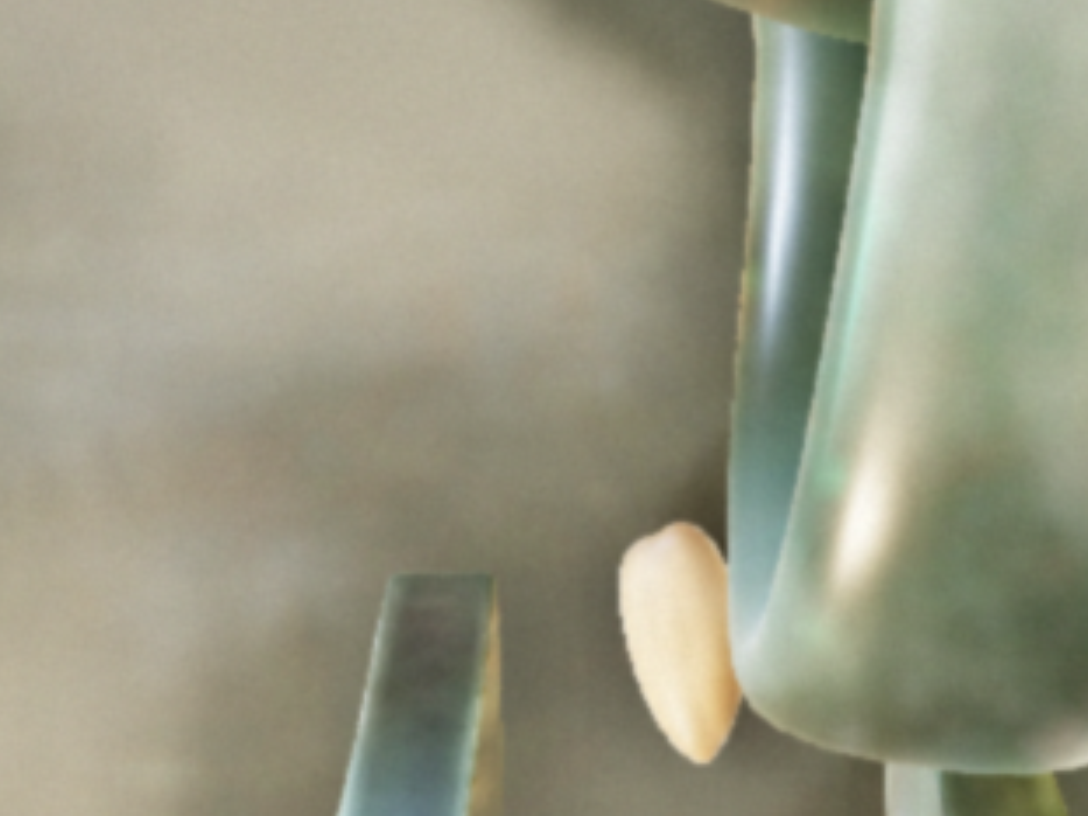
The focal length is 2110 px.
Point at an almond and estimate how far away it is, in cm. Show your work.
Position in the image: (683, 625)
Endpoints: (666, 529), (693, 759)
Size in pixels = √((693 − 666)² + (759 − 529)²) = 232 px
True size ≈ 1.8 cm
Distance = focal length × true size ÷ size in pixels = 2110 × 1.8 ÷ 232 = 16.4 cm
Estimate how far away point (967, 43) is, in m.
0.072
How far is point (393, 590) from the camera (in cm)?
14.0
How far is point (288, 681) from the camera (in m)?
0.167
